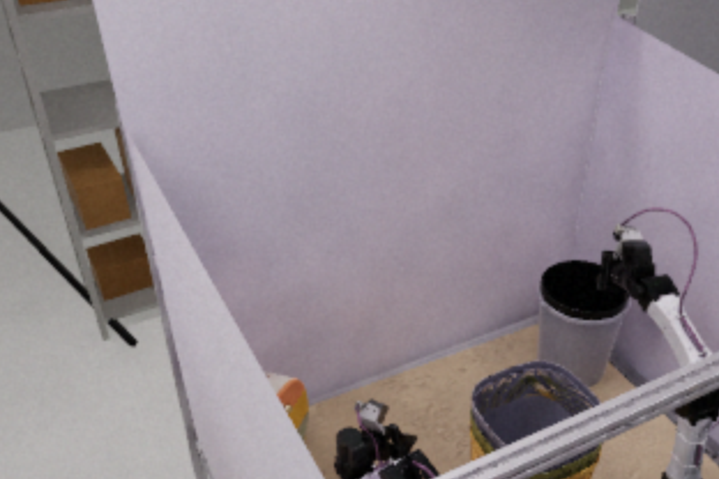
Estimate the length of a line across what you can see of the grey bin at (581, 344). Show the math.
Actual span ≈ 20.2 cm
Edges: (539, 333), (615, 342)
Span in pixels = sqrt((615 - 539)^2 + (342 - 333)^2) = 77 px
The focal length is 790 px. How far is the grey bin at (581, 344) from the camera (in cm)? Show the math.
Depth = focal length * actual span / span in pixels = 790 * 20.2 / 77 = 207.2 cm
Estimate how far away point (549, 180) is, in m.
2.18
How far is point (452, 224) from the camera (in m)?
2.09
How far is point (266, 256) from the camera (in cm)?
185.8
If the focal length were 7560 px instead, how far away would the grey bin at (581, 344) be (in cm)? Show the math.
Depth = focal length * actual span / span in pixels = 7560 * 20.2 / 77 = 1983.3 cm
